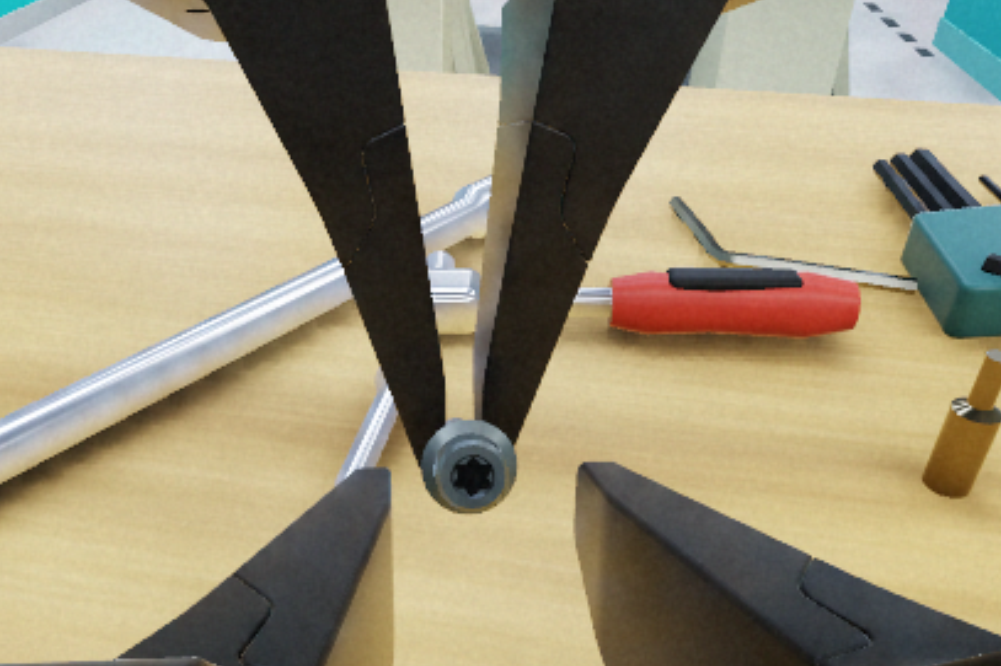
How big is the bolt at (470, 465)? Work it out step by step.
Actual size ~ 1.3 cm
Endpoints: (421, 465), (515, 465)
Size in pixels = 515 - 421 = 94 px
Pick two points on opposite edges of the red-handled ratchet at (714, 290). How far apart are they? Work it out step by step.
Actual size ~ 2.0 cm
Endpoints: (713, 331), (715, 268)
Size in pixels = sqrt((715 - 713)**2 + (331 - 268)**2) = 63 px
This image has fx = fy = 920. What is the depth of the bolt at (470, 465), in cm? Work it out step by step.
Depth = focal length * actual size / size in pixels = 920 * 1.3 / 94 = 12.7 cm
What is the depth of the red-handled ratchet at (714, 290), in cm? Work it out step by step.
Depth = focal length * actual size / size in pixels = 920 * 2.0 / 63 = 29.2 cm
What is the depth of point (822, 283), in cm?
29.1
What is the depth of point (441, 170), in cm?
43.1
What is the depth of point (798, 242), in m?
0.368
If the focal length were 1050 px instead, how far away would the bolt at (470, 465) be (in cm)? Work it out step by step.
Depth = focal length * actual size / size in pixels = 1050 * 1.3 / 94 = 14.5 cm
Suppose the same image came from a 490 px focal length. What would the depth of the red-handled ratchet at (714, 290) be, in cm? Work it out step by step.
Depth = focal length * actual size / size in pixels = 490 * 2.0 / 63 = 15.6 cm
